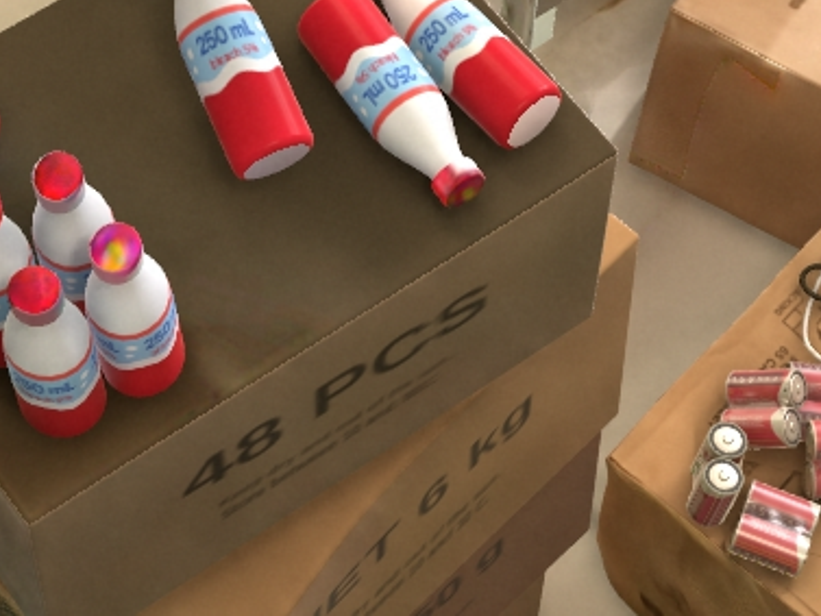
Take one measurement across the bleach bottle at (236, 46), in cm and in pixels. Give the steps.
Physical span: about 4.6 cm
Opposite edges: (187, 69), (265, 34)
Apparent span = sqrt((265 - 187)^2 + (69 - 34)^2) = 85 px
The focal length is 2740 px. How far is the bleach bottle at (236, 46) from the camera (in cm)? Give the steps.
Depth = focal length * physical span / apparent span = 2740 * 4.6 / 85 = 148.3 cm
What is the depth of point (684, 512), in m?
2.222
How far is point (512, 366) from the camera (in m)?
1.663
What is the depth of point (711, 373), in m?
2.285
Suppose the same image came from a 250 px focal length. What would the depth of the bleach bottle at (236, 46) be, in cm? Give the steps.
Depth = focal length * physical span / apparent span = 250 * 4.6 / 85 = 13.5 cm
